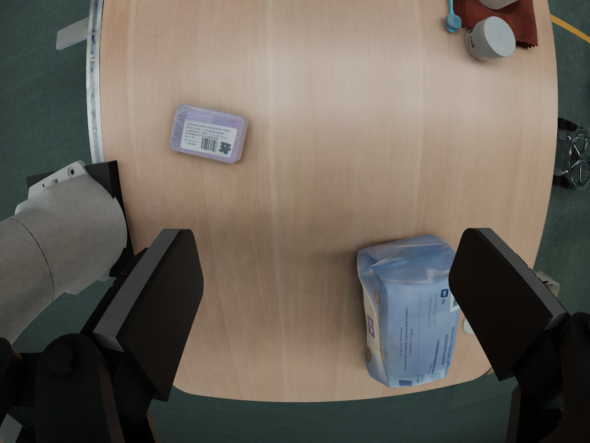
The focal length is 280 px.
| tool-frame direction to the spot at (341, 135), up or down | down |
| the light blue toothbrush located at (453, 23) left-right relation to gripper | right |
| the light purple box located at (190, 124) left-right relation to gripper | left |
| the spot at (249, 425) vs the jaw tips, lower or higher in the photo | lower |
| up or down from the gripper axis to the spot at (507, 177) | down |
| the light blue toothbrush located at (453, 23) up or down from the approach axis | up |
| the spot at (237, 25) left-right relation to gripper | left |
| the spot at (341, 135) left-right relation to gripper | right |
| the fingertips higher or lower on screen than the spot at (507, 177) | lower |
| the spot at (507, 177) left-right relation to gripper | right |
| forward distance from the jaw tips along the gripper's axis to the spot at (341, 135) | 26.5 cm |
